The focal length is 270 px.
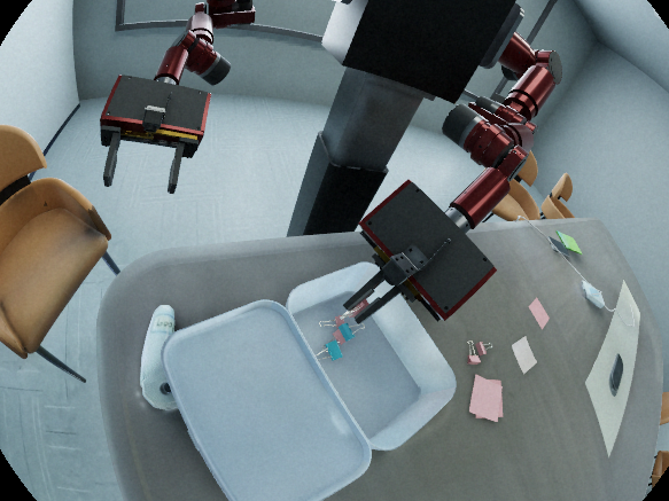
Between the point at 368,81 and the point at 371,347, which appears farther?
the point at 368,81

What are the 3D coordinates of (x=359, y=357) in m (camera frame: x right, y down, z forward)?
(0.036, 0.154, 0.372)

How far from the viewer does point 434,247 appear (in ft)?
0.942

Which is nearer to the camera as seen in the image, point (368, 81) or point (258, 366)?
point (258, 366)

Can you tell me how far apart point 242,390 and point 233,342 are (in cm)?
5.4

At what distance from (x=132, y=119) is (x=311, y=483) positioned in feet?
1.520

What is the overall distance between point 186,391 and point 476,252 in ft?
1.132

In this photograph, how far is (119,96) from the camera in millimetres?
236

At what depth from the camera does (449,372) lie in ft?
1.033

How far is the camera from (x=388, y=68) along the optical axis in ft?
1.370

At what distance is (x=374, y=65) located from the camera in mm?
410

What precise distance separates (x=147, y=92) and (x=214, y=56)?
0.568ft

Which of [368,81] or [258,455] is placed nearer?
[258,455]

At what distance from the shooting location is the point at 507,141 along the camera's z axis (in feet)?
0.915

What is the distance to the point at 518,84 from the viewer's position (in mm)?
450

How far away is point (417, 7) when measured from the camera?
0.317m

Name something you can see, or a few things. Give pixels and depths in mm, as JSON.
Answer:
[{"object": "white sticky note", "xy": [524, 365], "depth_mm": 455}, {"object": "plastic box", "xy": [292, 446], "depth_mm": 226}]

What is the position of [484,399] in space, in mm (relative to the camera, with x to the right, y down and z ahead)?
(264, 265, 380)
